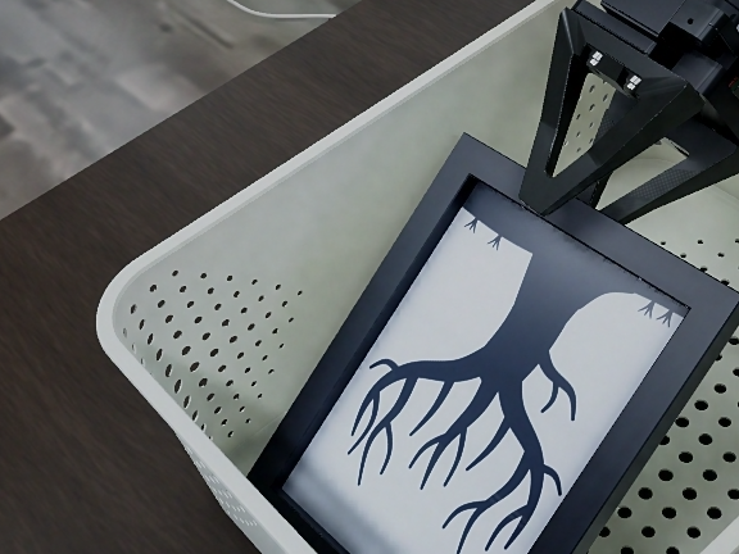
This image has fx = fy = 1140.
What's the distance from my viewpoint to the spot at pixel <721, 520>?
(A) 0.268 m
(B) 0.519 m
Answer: (B)
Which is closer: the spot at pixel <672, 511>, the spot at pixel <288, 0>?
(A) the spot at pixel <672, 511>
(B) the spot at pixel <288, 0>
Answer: (A)
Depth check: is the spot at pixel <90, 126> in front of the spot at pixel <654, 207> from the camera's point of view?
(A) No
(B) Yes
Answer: (A)
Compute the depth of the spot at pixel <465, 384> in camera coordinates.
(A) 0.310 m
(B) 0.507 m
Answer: (B)
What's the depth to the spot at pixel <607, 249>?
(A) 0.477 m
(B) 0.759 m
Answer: (A)
